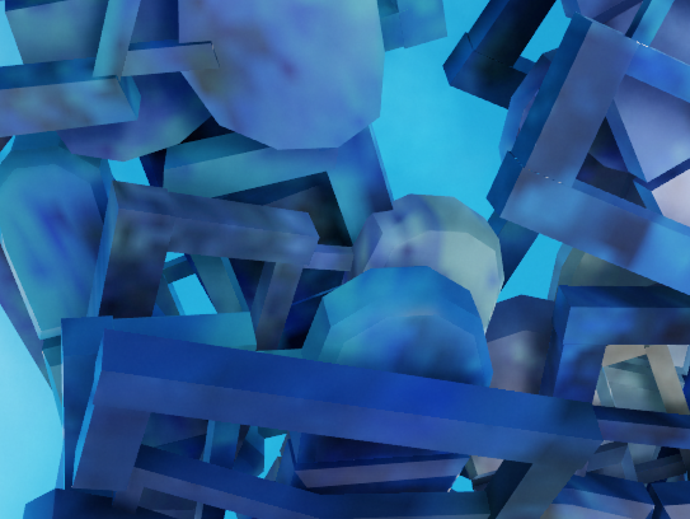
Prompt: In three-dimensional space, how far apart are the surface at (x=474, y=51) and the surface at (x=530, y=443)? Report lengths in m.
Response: Just about 0.025 m.

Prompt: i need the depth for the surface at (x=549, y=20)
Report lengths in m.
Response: Maybe 0.073 m.

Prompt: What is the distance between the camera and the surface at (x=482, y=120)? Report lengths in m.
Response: Roughly 0.075 m.

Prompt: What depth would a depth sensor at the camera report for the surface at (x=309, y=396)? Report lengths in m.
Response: Maybe 0.055 m.

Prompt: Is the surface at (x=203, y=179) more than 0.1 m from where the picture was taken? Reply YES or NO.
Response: NO

